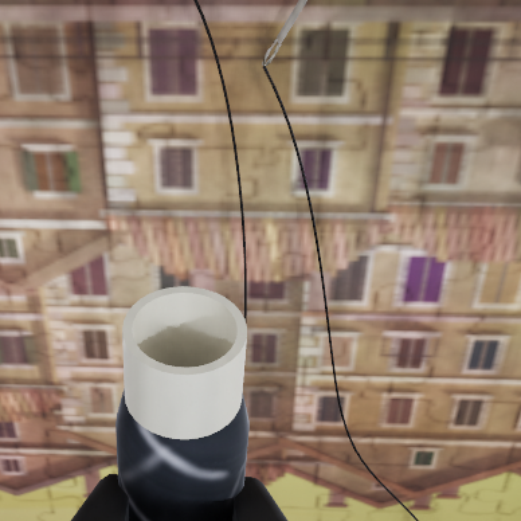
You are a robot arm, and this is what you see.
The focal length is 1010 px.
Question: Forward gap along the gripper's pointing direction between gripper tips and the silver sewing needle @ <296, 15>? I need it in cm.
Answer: 4.4 cm

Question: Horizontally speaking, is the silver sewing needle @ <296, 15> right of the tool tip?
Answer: yep

